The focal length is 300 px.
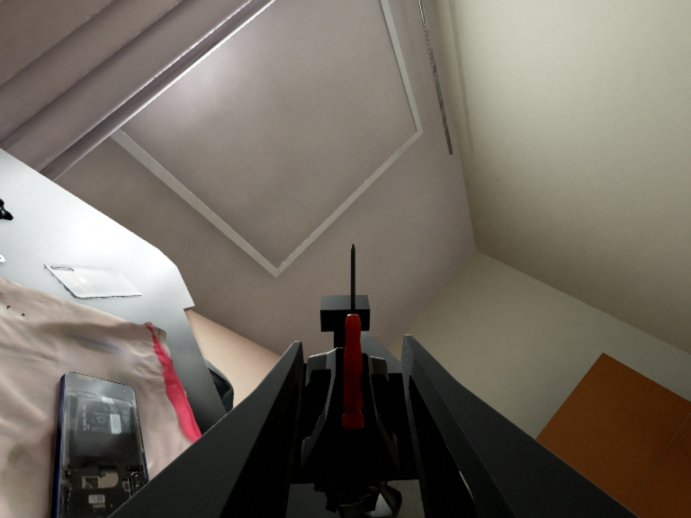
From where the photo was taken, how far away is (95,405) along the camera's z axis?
29.2 centimetres

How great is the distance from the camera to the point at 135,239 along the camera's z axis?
2.574ft

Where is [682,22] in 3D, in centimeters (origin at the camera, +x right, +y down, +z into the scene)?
(119.0, -83.4, 105.3)

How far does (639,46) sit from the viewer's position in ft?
3.864

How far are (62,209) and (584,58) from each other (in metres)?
1.967

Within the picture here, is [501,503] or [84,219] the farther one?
[84,219]

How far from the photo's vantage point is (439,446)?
92 millimetres

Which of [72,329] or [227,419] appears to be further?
[72,329]

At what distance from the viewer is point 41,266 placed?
412 mm

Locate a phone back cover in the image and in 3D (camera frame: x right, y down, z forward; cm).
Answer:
[89,277], at (-41.0, 3.0, 47.8)

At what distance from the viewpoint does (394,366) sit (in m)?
0.832

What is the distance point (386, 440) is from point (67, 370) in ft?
1.132

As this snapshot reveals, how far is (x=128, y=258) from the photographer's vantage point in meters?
0.655

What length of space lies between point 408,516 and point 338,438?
17.2 centimetres

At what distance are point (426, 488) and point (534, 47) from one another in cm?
196.2

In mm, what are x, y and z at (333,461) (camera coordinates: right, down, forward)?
(-6, 107, 157)

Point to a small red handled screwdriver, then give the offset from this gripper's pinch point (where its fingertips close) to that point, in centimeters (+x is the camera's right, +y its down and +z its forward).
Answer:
(353, 339), offset (0.1, 0.0, 1.5)

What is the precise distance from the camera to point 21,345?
28.7cm

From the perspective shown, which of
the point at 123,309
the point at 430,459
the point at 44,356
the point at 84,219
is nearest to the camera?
the point at 430,459
